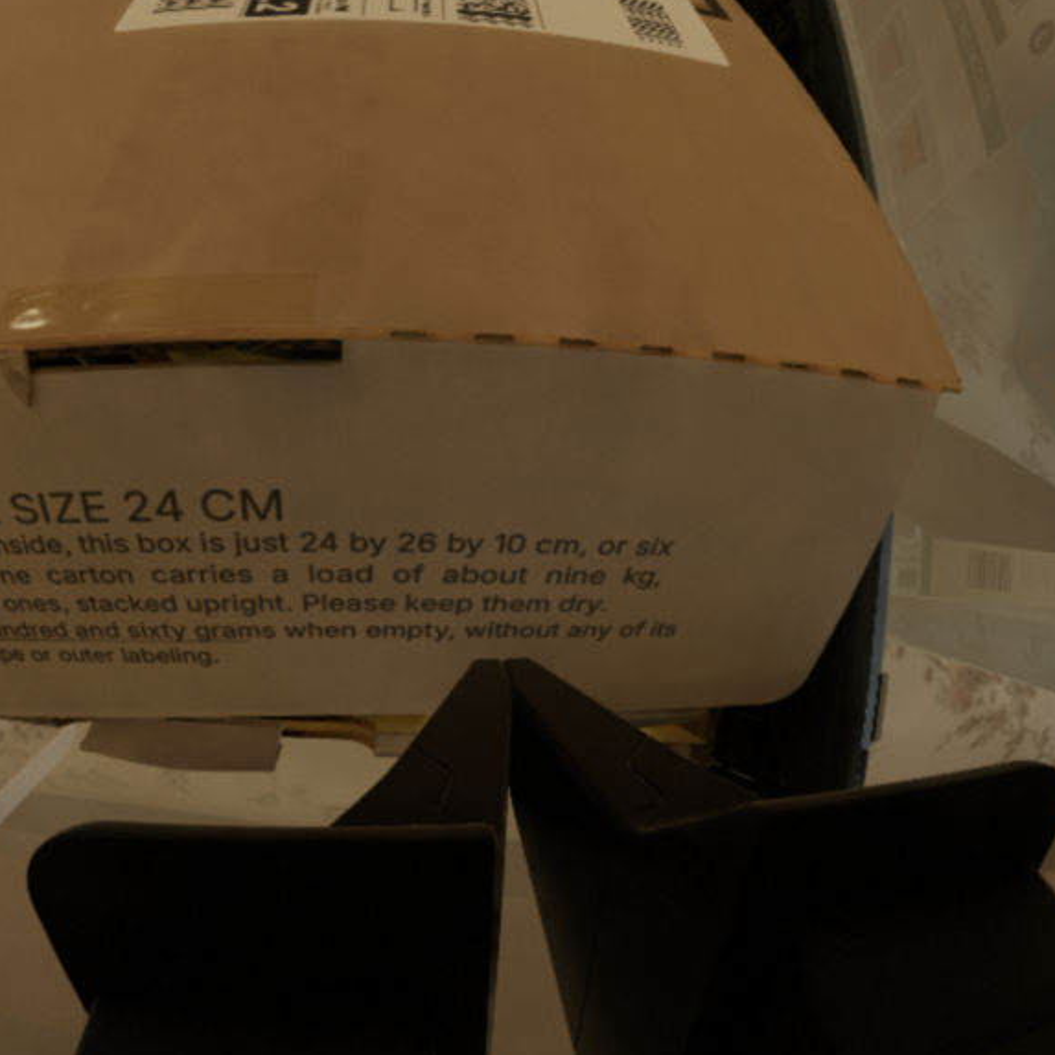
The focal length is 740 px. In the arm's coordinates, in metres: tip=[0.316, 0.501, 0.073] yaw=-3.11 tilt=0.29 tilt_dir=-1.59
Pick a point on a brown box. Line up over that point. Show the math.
Brown box: at (536, 234)
Where the gripper would land: (476, 648)
Error right in the image ≈ 0.010 m
Error up in the image ≈ 0.075 m
Image right, in the arm's axes = (cos(yaw), sin(yaw)) = (cos(-3.11), sin(-3.11)) = (-1.000, -0.032)
Image up, in the arm's axes = (-sin(yaw), cos(yaw)) = (0.032, -1.000)
Move = error right × image right + error up × image up = 0.010 × (-1.000, -0.032) + 0.075 × (0.032, -1.000) = (-0.008, -0.075) m
Target = tip + move = (0.316, 0.501) + (-0.008, -0.075) = (0.308, 0.426) m
Distance to move = √((-0.008)² + (-0.075)²) = 0.075 m
Lined up already (within 0.02 m)? 0.075 ≥ 0.02, so no
